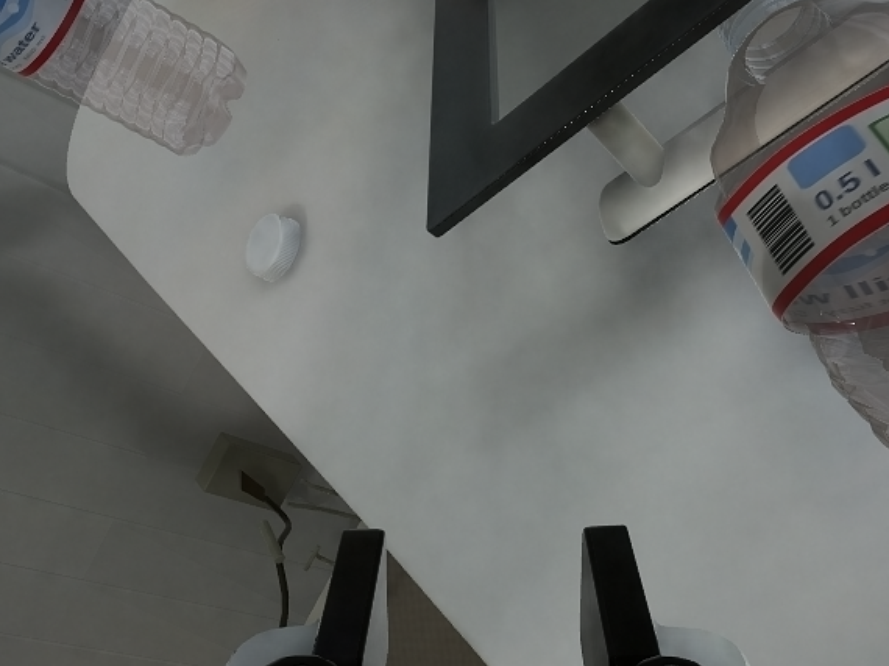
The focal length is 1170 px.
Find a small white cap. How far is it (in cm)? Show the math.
Pixel: (279, 240)
Endpoints: (262, 277), (283, 217)
Apparent size = √((283 − 262)² + (277 − 217)²) = 64 px
Actual size ≈ 2.8 cm
Depth = focal length × actual size ÷ apparent size = 1170 × 2.8 ÷ 64 = 51.2 cm
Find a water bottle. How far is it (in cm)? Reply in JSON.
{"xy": [159, 75], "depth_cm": 56.7}
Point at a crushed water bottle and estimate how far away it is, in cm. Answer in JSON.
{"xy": [877, 175], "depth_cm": 24.7}
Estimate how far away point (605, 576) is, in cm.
17.2
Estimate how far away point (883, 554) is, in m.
0.270
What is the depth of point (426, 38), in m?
0.497
